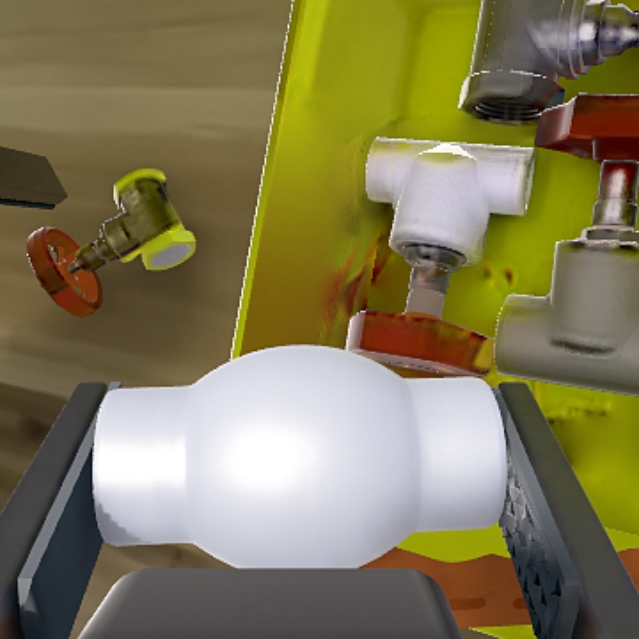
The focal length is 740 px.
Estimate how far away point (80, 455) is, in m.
0.127
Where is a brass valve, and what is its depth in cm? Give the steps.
Location: (149, 228)
Opposite edges: (41, 282), (174, 207)
Apparent size = √((174 - 41)² + (282 - 207)²) = 153 px
Physical size ≈ 7.3 cm
Distance from the camera = focal length · physical size / apparent size = 740 · 7.3 / 153 = 35.3 cm
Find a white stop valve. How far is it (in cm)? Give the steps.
Location: (441, 222)
Opposite edges: (427, 374), (452, 142)
Apparent size = √((452 - 427)² + (374 - 142)²) = 233 px
Physical size ≈ 9.2 cm
Distance from the camera = focal length · physical size / apparent size = 740 · 9.2 / 233 = 29.2 cm
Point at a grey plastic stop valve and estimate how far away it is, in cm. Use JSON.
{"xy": [572, 325], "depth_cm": 26.3}
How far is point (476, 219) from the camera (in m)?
0.286
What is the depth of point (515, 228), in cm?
31.0
